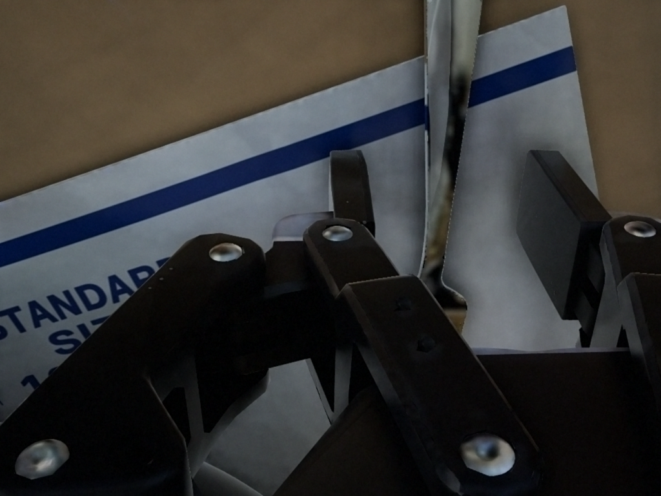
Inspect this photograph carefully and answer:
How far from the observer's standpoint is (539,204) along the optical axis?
0.520ft

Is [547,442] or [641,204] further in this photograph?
[641,204]

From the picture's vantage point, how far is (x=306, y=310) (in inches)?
4.89

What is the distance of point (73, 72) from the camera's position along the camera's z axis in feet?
0.556

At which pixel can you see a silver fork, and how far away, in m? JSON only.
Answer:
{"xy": [457, 29], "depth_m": 0.155}

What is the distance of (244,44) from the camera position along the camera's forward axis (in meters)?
0.168

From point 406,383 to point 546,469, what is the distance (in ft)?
0.059

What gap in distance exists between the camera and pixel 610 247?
0.123 metres

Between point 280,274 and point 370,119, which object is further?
point 370,119

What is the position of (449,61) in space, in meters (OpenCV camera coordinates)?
(0.025, -0.039, 0.158)

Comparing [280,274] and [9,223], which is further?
[9,223]

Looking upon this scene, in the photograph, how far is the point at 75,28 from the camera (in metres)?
0.165

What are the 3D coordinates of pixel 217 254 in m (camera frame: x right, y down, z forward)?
(-0.018, 0.001, 0.118)

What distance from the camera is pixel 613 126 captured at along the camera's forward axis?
182 millimetres

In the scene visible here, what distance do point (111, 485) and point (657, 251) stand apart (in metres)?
0.091

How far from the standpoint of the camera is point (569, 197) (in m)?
0.145

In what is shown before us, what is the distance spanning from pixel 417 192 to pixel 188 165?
0.185 feet

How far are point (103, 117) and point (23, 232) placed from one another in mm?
37
